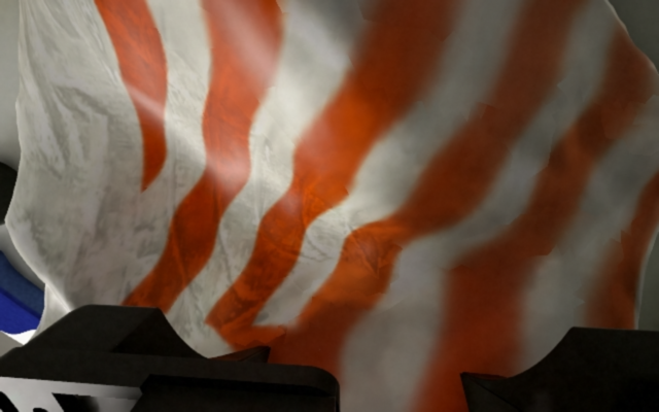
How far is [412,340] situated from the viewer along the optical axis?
0.10 metres

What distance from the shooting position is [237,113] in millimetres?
88

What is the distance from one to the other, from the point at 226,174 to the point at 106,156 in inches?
2.15

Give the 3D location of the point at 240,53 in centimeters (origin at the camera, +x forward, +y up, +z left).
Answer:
(6.9, 4.4, 2.5)

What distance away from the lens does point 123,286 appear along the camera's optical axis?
117mm

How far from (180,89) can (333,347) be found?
125 millimetres

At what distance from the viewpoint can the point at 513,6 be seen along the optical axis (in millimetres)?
72

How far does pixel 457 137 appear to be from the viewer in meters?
0.07

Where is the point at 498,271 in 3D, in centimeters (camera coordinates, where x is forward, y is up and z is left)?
(9.6, -2.6, -6.7)

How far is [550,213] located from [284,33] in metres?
0.11

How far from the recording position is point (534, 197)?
0.09 meters

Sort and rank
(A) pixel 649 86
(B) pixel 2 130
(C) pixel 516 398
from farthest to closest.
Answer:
(B) pixel 2 130 > (A) pixel 649 86 > (C) pixel 516 398

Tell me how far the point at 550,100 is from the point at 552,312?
0.07 meters

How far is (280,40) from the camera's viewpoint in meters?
0.06

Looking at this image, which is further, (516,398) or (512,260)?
(512,260)

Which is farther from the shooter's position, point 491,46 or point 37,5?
point 37,5

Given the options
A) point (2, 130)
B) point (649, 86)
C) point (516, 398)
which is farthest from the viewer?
point (2, 130)

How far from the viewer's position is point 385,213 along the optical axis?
0.308ft

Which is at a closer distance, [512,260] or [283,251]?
[512,260]

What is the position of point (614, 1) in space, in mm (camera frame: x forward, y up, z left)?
(109, 92, -128)

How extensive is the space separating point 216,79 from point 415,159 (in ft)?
0.23

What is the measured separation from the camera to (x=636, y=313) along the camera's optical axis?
9.4 cm

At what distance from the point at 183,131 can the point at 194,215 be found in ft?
0.13
